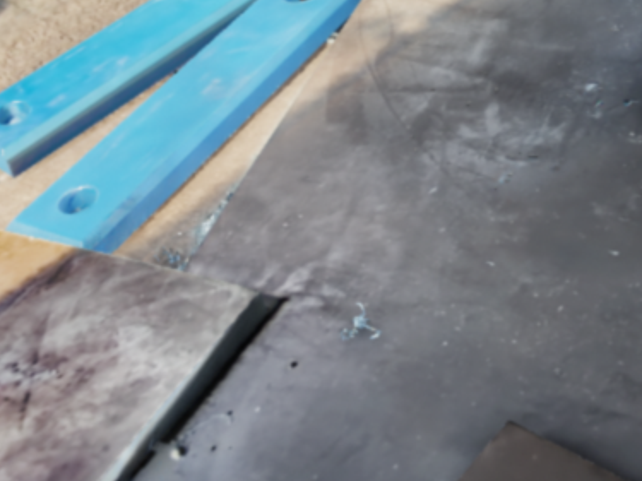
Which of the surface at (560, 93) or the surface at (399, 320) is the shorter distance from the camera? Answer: the surface at (399, 320)
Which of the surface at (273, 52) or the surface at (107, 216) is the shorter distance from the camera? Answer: the surface at (107, 216)
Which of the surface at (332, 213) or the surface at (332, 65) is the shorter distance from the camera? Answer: the surface at (332, 213)
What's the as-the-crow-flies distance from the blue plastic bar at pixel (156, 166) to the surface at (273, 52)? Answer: about 8.1 in
